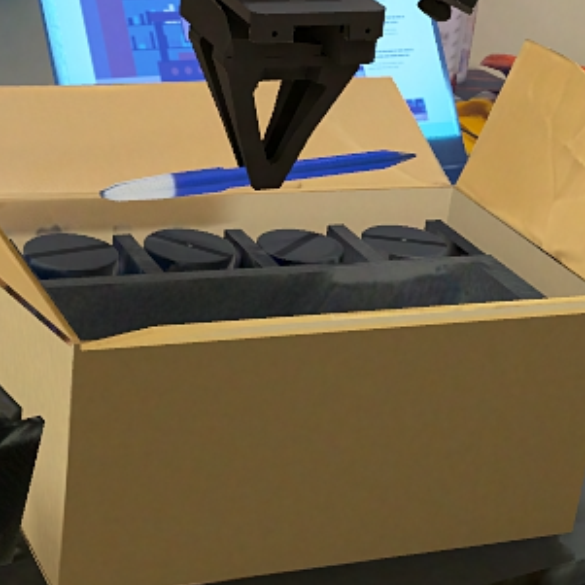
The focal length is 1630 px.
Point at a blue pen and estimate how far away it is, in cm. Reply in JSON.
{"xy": [172, 187], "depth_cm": 77.6}
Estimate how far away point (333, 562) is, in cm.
81.4
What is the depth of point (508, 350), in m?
0.800
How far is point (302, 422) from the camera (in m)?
0.768
